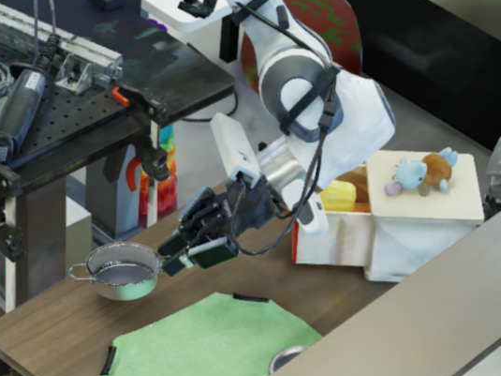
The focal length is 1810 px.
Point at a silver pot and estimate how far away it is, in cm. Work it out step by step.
Position in the image: (117, 269)
Edges: (88, 256), (156, 284)
Size in the image = √((156 - 88)² + (284 - 256)²) = 74 px
True size ≈ 9.8 cm
Distance = focal length · true size / size in the image = 1810 · 9.8 / 74 = 239.7 cm
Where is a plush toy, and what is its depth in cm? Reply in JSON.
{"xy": [419, 172], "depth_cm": 240.5}
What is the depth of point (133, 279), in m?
2.382
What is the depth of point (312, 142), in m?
2.272
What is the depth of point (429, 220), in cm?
238.8
